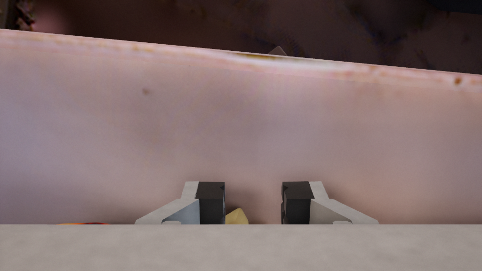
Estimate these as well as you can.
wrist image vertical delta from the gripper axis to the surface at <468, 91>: Up: 4 centimeters.
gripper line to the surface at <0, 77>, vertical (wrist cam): Up: 4 centimeters.
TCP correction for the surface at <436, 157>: Right: 8 centimeters, up: 1 centimeter.
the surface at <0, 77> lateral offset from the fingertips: Left: 10 centimeters.
